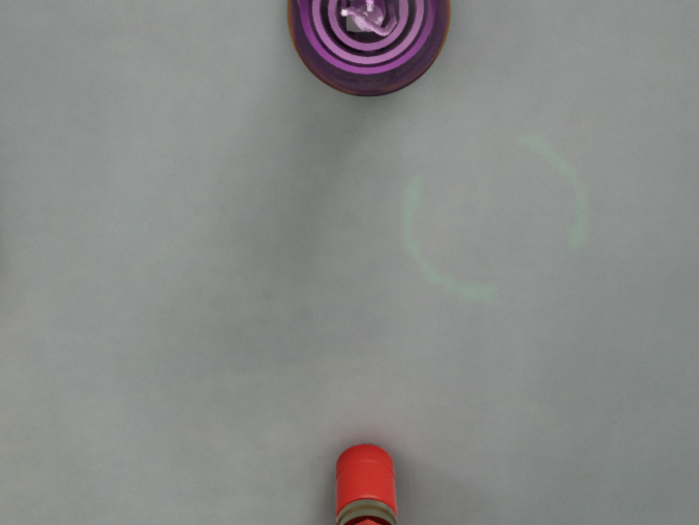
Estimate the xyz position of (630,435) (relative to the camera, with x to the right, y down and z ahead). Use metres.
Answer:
(0.059, 0.036, 0.184)

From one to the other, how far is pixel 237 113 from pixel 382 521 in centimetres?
8.1

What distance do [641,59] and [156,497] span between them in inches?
5.20

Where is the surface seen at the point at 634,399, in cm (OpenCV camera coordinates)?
(5.8, 2.8, 17.9)

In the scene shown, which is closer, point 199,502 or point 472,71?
point 472,71

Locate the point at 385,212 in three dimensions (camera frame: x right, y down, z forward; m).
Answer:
(0.006, -0.009, 0.157)

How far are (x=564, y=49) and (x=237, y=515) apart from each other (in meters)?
0.120

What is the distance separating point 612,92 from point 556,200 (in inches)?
0.82

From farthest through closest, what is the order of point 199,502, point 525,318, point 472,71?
point 199,502, point 525,318, point 472,71

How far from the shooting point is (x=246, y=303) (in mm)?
166

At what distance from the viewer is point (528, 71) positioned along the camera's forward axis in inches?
5.68

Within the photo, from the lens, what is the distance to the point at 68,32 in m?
0.140

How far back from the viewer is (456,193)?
6.11 inches

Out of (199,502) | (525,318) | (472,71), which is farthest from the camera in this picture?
(199,502)

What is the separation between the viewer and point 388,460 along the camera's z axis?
182 mm

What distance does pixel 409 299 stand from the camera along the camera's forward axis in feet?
0.545

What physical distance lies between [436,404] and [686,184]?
0.210 feet

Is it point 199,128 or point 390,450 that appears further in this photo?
point 390,450

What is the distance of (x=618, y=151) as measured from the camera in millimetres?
152

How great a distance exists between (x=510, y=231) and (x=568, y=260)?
0.013m

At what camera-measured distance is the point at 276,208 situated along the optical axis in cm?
15.6

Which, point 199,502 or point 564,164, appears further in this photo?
point 199,502

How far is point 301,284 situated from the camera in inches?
6.47
